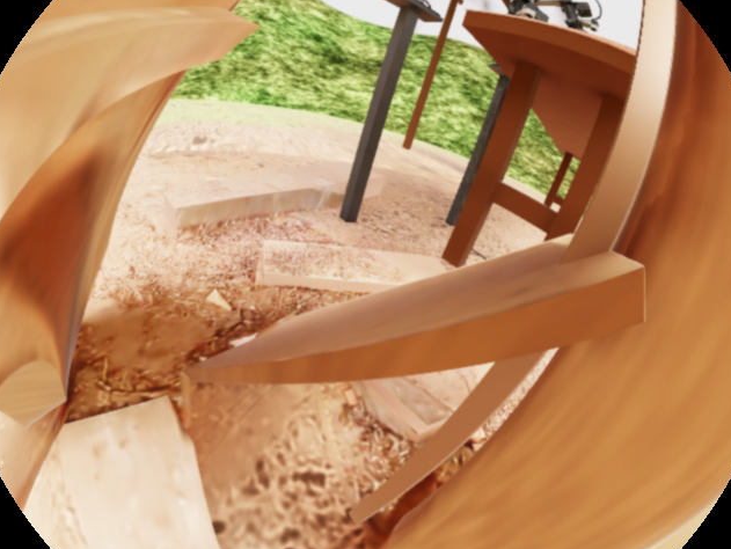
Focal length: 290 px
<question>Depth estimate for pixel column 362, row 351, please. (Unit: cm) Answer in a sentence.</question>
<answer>I'd say 13.5 centimeters.</answer>
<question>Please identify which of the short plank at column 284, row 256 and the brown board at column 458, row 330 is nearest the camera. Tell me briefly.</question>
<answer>the brown board</answer>
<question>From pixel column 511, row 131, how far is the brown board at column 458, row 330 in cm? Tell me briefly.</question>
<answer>84.5 centimeters</answer>
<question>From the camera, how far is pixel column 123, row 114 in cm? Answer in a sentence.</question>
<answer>Its depth is about 12.0 centimeters.</answer>
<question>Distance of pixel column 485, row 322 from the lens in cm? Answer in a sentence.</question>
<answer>I'd estimate 9.8 centimeters.</answer>
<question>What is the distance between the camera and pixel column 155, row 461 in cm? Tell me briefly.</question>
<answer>Around 22.0 centimeters.</answer>
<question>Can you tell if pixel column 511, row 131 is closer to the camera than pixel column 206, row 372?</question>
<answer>no</answer>
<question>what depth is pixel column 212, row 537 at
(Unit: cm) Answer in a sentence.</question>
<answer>It's 18.0 centimeters away.</answer>
